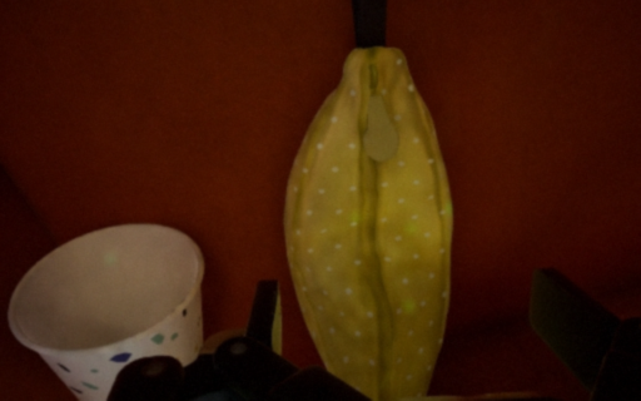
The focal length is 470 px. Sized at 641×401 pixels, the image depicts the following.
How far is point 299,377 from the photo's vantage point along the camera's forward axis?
0.09 metres

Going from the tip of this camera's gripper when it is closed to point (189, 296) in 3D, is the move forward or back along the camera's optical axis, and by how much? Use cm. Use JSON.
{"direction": "forward", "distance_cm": 4.3}

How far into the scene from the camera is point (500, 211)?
0.26m

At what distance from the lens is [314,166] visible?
199mm

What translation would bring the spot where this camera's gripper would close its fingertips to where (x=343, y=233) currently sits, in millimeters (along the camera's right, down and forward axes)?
(-18, -15, 42)

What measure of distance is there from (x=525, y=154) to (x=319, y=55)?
0.12 m

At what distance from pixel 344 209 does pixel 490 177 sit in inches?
3.68

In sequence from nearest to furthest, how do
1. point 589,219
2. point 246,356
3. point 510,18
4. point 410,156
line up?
point 246,356, point 410,156, point 510,18, point 589,219

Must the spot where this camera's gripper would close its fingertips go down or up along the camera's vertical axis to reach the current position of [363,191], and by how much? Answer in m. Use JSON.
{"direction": "up", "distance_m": 0.034}

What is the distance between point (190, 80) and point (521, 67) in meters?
0.16

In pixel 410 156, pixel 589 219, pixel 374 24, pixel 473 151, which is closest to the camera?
pixel 374 24

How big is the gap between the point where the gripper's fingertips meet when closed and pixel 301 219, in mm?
62

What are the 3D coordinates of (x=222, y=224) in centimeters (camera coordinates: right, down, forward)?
(-5.5, 1.4, 26.0)

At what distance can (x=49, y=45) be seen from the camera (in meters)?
0.22

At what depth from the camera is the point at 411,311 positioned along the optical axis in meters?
0.22

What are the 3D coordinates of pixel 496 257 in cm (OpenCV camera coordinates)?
(10.4, 3.4, 27.5)

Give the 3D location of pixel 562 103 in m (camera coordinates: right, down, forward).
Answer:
(0.123, -0.049, 0.236)

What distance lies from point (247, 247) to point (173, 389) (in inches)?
6.59

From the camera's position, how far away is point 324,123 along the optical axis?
191mm

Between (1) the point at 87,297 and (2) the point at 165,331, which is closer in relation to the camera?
(2) the point at 165,331

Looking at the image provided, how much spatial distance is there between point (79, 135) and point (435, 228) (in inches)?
7.24

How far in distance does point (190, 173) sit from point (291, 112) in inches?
2.49

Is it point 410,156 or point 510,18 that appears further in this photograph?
point 510,18

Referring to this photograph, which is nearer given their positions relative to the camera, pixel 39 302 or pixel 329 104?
pixel 329 104

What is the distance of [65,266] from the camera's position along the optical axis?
0.812 feet

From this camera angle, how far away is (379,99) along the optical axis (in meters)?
0.18

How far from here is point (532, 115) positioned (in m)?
0.24
